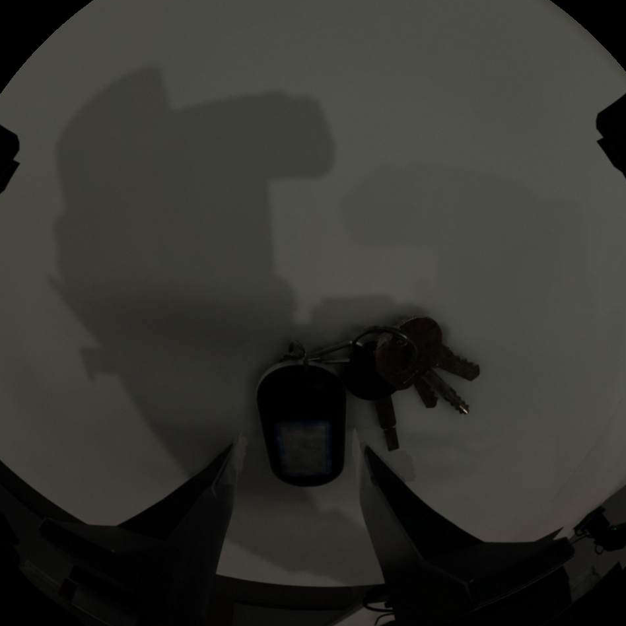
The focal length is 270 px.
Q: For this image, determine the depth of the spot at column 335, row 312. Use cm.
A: 10.1 cm
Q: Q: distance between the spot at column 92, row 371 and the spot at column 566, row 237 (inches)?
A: 10.1 in
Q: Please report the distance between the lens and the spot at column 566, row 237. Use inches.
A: 3.5 in
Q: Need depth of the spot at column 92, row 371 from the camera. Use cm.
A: 10.9 cm
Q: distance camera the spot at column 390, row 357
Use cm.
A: 9.6 cm
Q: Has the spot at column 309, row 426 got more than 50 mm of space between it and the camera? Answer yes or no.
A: Yes
